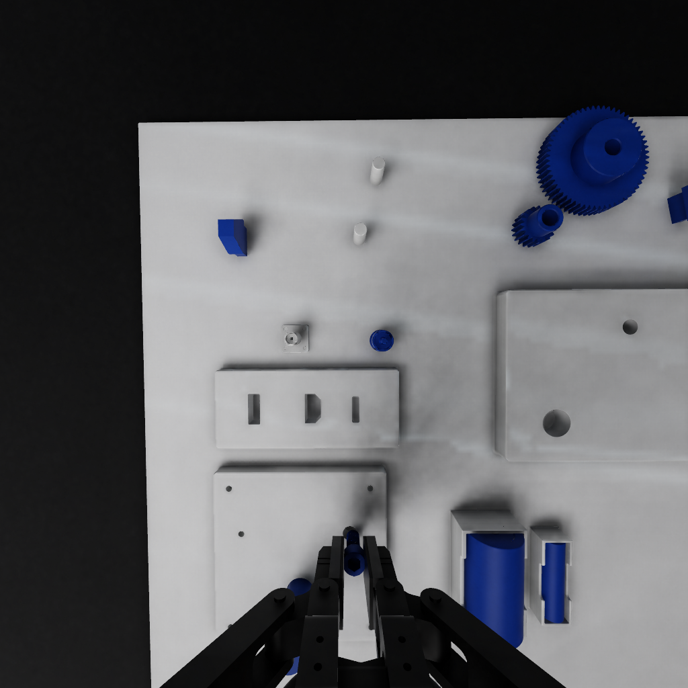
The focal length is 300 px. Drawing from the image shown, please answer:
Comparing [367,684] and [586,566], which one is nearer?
[367,684]

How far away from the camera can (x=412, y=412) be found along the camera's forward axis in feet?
0.640

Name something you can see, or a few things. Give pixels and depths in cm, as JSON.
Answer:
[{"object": "small blue block", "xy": [232, 237], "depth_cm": 16.8}, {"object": "small blue gear", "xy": [538, 222], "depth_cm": 17.1}, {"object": "large blue gear", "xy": [588, 178], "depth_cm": 17.7}, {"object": "thin blue cylinder", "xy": [551, 609], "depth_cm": 18.4}]

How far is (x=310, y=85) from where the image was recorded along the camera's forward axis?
0.197 metres

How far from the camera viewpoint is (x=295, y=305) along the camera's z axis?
0.194 metres

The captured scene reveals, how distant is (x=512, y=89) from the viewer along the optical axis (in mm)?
196

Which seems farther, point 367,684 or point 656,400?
point 656,400

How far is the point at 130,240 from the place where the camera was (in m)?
0.200

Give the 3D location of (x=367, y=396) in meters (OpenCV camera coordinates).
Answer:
(0.015, 0.033, 0.187)

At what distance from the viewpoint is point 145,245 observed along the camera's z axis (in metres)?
0.194

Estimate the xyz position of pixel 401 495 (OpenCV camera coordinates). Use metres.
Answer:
(0.038, 0.101, 0.196)

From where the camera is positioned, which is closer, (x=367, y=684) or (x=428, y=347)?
(x=367, y=684)

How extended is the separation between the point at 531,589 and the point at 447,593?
5.4cm

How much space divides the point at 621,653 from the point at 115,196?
1.501 feet

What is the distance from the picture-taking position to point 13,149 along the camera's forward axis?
0.199 meters

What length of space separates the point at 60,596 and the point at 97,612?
0.091ft

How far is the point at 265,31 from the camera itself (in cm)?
19.6

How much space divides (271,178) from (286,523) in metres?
0.222
